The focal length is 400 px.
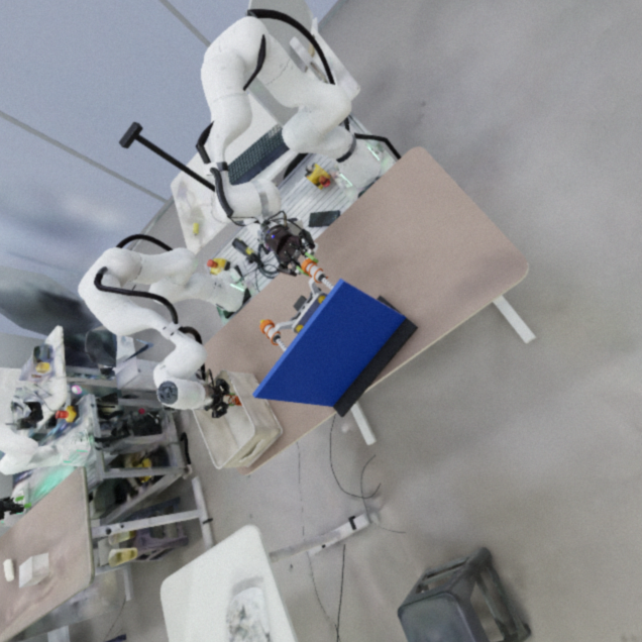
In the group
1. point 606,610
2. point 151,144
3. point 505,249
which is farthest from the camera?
point 606,610

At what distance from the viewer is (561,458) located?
1.662 meters

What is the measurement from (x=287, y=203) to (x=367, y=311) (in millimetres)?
989

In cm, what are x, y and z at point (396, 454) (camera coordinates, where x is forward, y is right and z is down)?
(207.0, 38.7, 68.8)

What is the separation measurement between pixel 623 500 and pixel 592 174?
139.3 centimetres

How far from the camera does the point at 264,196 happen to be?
3.696 feet

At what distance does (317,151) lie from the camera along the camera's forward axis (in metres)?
1.408

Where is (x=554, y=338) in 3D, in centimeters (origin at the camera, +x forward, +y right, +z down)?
(177.8, 103.2, 7.8)

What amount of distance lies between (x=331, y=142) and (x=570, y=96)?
1413mm

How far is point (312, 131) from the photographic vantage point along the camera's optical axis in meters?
1.324

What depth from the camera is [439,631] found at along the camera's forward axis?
1.396m

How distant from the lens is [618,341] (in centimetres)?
164.3

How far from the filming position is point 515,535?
1693mm

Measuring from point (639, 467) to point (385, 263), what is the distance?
49.23 inches

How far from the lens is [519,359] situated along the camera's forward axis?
1.840 meters

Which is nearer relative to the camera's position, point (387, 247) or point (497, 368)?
point (387, 247)

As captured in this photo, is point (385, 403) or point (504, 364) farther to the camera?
point (385, 403)
